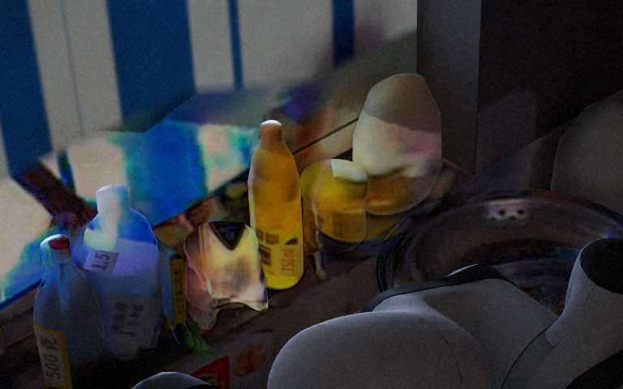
Of the spot at column 523, row 322 and the large bottle located at column 113, row 241, the one nearer the lens is the spot at column 523, row 322.
A string stretched from the large bottle located at column 113, row 241 to the yellow jar located at column 341, row 225 would measure 0.36 m.
The depth of the spot at column 509, row 247 is 2.14 m.
The distance from the camera to the yellow jar located at column 341, row 225 comes out to 1.98 m.
As the crow flies, the spot at column 523, row 322 to the yellow bottle located at column 286, row 246 is 0.71 m.
Along the camera's viewing axis, the yellow bottle located at column 286, row 246 is 1.91 m out.
